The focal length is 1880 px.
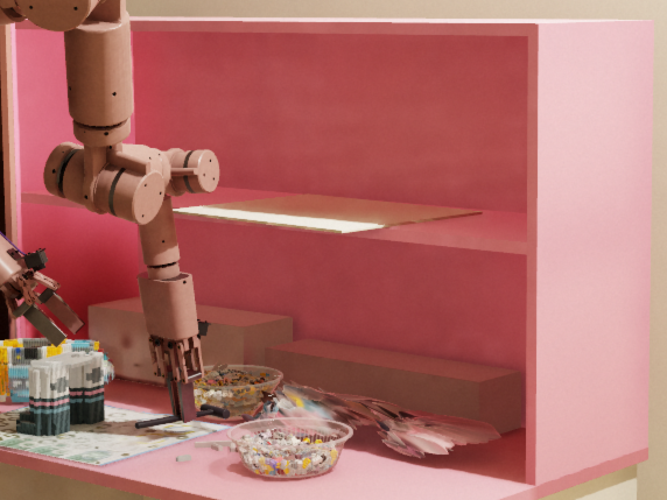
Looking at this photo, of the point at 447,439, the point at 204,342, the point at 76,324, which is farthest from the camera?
the point at 204,342

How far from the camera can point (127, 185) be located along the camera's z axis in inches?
84.91

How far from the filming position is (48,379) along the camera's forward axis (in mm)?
2556

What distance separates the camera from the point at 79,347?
9.111ft

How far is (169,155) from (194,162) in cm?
3.8

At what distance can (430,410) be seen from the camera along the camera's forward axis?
257.0cm

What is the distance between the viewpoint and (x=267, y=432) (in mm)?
2423

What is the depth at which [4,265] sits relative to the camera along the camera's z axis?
8.050 feet

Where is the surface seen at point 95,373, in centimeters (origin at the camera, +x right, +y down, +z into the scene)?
(-33.2, 17.2, 263.0)

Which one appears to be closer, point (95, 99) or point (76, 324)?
point (95, 99)

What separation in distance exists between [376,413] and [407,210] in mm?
286

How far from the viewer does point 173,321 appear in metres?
2.483

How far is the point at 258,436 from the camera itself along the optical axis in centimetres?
241.4

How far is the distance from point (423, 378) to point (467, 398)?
76 millimetres

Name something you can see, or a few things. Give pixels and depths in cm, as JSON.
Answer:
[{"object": "white instruction manual", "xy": [81, 444], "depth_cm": 251.9}]

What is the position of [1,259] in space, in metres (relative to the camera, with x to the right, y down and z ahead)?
(-0.431, 0.012, 2.456)

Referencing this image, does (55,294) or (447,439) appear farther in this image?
(55,294)

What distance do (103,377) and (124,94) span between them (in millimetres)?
639
